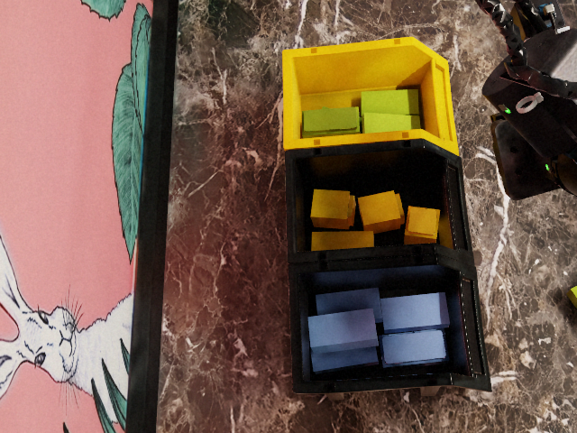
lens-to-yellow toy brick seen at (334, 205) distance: 70.1 centimetres.
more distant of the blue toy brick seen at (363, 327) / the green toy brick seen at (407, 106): The green toy brick.
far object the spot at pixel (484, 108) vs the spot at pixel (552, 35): The spot at pixel (484, 108).
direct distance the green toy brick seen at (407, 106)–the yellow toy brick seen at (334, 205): 14.7 centimetres.
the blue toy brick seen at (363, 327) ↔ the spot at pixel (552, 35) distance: 32.4 centimetres.
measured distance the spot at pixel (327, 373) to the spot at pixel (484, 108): 34.0 centimetres.
